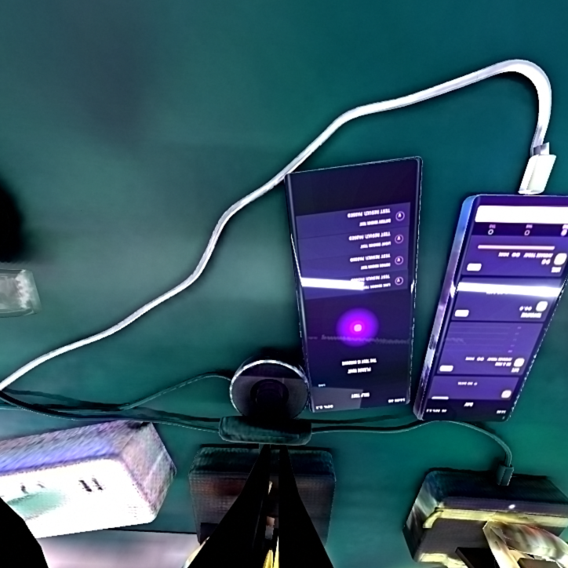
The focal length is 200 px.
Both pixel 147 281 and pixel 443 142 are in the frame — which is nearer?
pixel 443 142

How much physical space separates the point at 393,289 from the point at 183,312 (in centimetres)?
13.9

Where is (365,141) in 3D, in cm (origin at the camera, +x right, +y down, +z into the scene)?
(4.4, -7.7, 10.8)

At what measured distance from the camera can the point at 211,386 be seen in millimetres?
153

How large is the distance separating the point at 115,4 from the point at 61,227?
0.116 m

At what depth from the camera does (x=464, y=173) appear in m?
0.110

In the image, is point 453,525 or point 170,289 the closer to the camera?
point 170,289

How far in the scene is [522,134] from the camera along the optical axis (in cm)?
10.4

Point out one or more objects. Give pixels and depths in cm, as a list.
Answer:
- smartphone (347, 347): 12.9 cm
- white charging cable (540, 154): 10.2 cm
- black round charging dock (256, 391): 13.5 cm
- dark cable (55, 413): 14.8 cm

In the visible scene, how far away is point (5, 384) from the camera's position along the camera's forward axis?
12.7 cm

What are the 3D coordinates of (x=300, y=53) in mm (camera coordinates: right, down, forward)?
(8, -113, 100)

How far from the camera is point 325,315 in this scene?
12.4cm

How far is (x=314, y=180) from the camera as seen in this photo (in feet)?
0.346

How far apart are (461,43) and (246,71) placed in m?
0.106

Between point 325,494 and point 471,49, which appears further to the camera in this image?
point 325,494

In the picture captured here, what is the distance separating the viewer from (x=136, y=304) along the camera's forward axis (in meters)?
0.137

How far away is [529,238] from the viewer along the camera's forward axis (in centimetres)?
10.8

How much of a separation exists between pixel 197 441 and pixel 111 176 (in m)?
0.205
